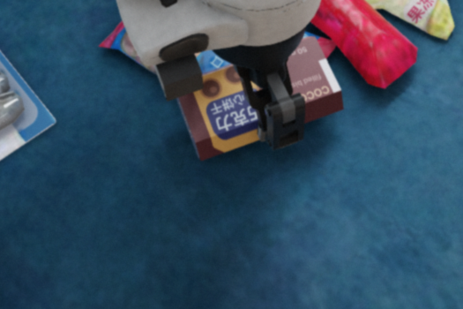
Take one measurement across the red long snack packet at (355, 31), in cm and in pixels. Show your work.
Physical size ≈ 5.0 cm
Opposite edges: (339, 49), (375, 10)
Apparent size = sqrt((375 - 339)^2 + (49 - 10)^2) = 53 px
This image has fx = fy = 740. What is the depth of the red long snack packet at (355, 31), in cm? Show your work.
Distance from the camera = focal length * physical size / apparent size = 740 * 5.0 / 53 = 69.8 cm
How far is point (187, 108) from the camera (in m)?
0.62
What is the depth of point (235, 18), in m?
0.43
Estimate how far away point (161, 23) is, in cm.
44.0
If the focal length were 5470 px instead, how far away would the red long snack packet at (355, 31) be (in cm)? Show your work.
Distance from the camera = focal length * physical size / apparent size = 5470 * 5.0 / 53 = 516.0 cm
